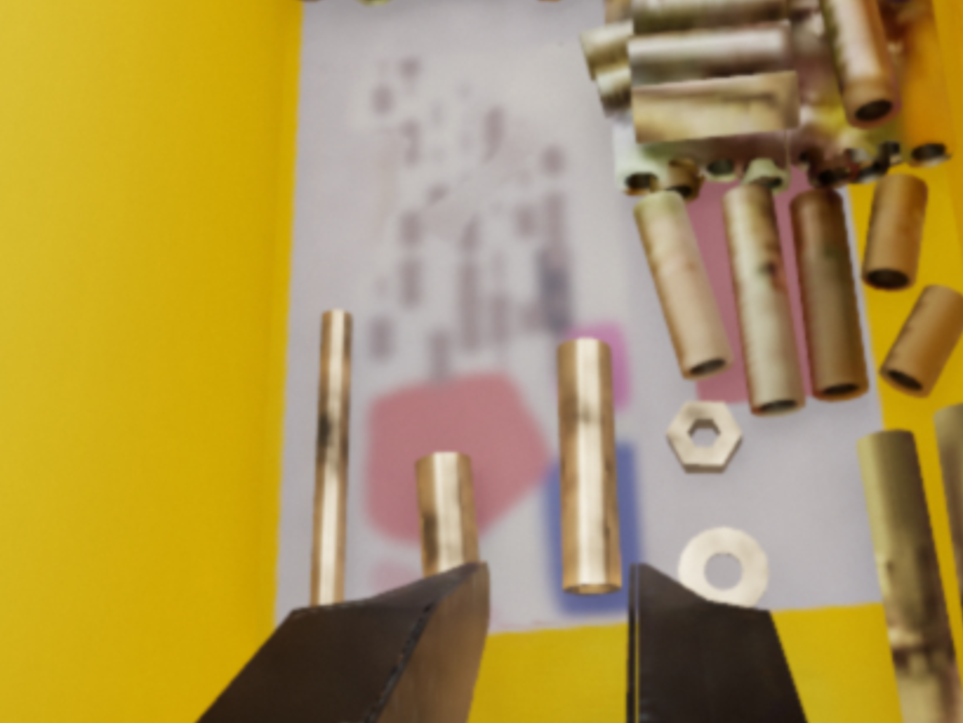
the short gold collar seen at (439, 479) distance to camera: 0.160 m
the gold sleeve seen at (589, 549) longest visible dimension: 0.038 m
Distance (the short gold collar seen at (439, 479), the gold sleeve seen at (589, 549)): 0.025 m
